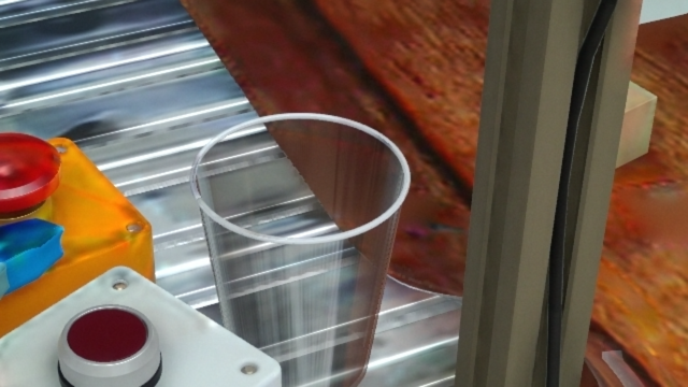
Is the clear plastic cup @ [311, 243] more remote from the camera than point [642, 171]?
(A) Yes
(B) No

B

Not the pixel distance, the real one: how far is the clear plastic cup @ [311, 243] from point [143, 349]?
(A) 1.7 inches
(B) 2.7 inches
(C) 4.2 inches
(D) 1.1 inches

B

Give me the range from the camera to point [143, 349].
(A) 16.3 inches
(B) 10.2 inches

A

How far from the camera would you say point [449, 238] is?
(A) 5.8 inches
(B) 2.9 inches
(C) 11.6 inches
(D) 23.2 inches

D

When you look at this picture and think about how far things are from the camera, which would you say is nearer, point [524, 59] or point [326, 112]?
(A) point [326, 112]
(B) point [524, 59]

B

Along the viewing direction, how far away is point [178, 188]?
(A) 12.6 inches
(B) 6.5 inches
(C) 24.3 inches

C

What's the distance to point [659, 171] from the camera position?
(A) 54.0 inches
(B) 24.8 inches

B

